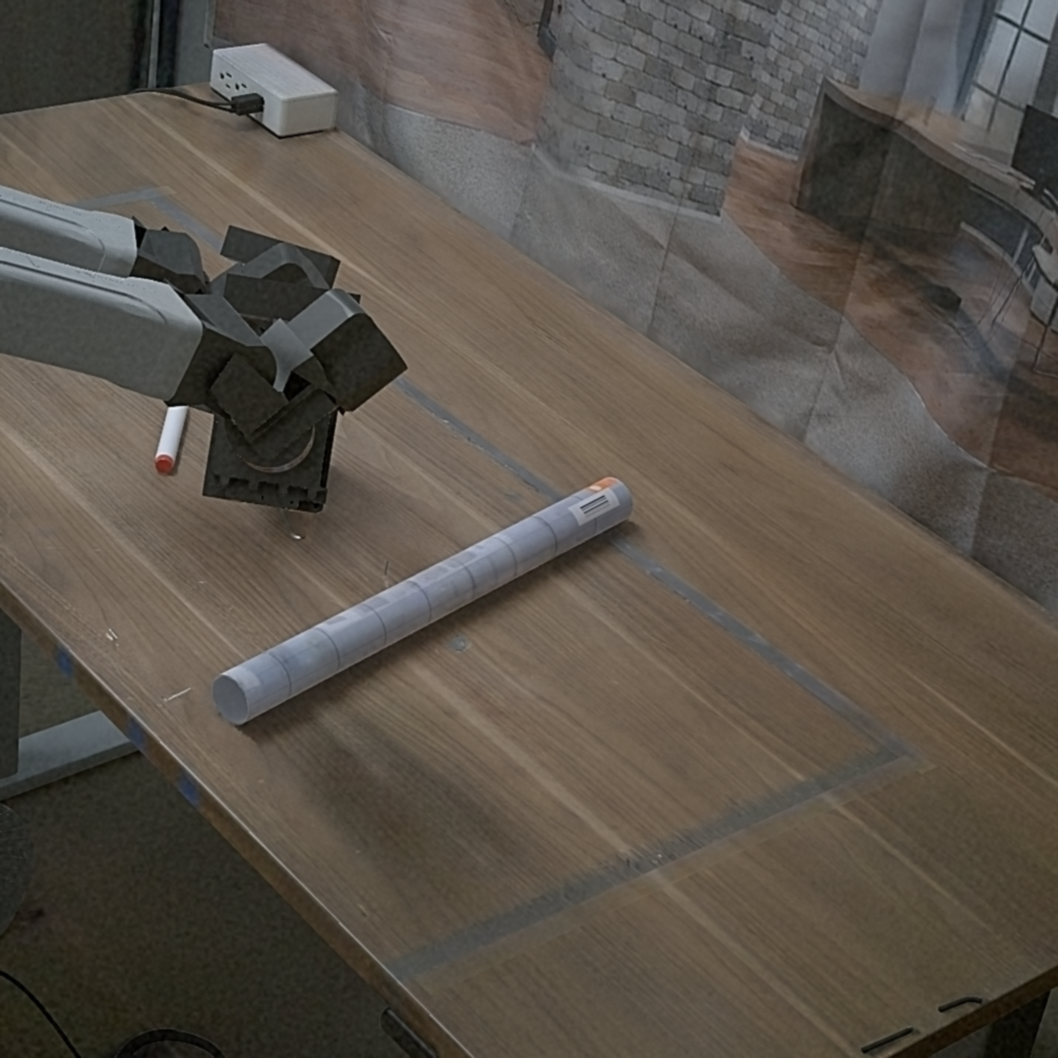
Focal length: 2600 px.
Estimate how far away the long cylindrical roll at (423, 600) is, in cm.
196.3
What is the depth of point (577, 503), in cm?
212.4
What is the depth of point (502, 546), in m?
2.06
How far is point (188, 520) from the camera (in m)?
2.09
